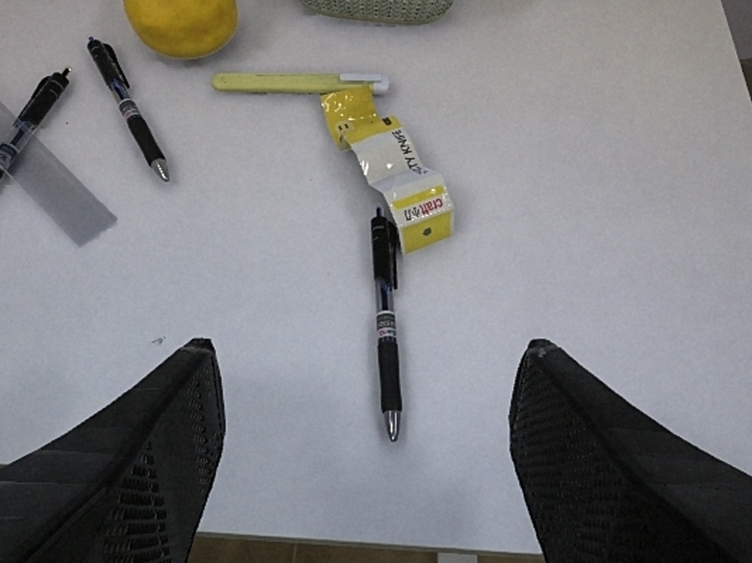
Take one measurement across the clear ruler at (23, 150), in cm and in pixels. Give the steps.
Real size ≈ 2.9 cm
Edge pixels: (4, 170), (36, 138)
Size in the image = √((36 − 4)² + (170 − 138)²) = 45 px
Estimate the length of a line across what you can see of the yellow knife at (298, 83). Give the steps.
Real size ≈ 12.4 cm
Edge pixels: (211, 83), (389, 83)
Size in the image = 389 − 211 = 178 px
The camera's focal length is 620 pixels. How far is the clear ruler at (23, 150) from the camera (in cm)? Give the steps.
Distance = focal length × real size / size in the image = 620 × 2.9 / 45 = 40.0 cm
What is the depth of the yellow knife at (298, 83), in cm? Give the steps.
Distance = focal length × real size / size in the image = 620 × 12.4 / 178 = 43.2 cm
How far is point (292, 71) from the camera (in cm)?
45.4
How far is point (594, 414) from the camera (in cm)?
8.7
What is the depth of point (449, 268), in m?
0.381
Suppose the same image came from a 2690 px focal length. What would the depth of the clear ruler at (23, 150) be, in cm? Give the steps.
Distance = focal length × real size / size in the image = 2690 × 2.9 / 45 = 173.4 cm
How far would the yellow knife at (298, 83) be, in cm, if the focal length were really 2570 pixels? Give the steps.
Distance = focal length × real size / size in the image = 2570 × 12.4 / 178 = 179.0 cm
